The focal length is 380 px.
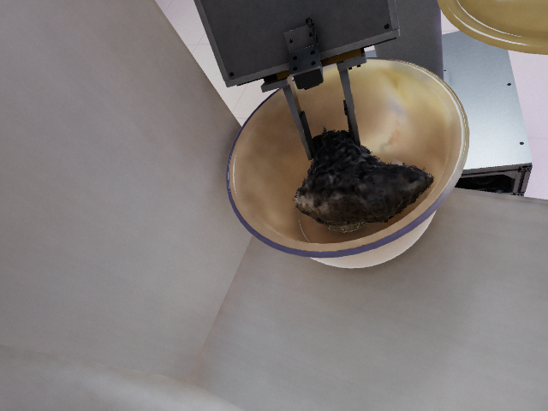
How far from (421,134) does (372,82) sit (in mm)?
77

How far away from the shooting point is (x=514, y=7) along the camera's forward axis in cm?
29.3

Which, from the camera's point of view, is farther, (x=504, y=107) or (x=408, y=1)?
(x=504, y=107)

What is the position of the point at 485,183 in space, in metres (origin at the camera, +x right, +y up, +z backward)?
(0.608, 0.063, -1.058)

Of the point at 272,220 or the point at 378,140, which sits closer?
the point at 272,220

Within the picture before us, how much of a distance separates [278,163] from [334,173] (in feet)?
0.38

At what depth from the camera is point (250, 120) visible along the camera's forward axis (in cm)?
42.5

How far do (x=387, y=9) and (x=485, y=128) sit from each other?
801 millimetres

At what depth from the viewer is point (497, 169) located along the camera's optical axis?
917 mm

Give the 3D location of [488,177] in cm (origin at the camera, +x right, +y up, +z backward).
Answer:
(61.6, 8.0, -105.8)

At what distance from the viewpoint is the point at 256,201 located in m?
0.40

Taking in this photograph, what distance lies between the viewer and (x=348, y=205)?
0.36 meters

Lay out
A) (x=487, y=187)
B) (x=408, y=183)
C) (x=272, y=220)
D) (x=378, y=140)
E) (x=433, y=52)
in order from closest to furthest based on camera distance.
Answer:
(x=408, y=183) → (x=272, y=220) → (x=378, y=140) → (x=433, y=52) → (x=487, y=187)

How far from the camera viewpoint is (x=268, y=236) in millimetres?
336

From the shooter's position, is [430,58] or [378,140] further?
[430,58]

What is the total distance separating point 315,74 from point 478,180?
933 mm

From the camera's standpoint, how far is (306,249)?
315 mm

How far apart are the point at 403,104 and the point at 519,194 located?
795 millimetres

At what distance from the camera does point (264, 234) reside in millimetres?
339

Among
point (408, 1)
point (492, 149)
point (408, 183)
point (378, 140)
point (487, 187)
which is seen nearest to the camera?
point (408, 183)

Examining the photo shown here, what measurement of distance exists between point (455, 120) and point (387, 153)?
0.483 feet

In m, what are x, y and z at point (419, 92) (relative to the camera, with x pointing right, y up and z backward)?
(0.145, 0.113, -0.369)

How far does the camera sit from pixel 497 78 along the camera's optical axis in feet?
3.36
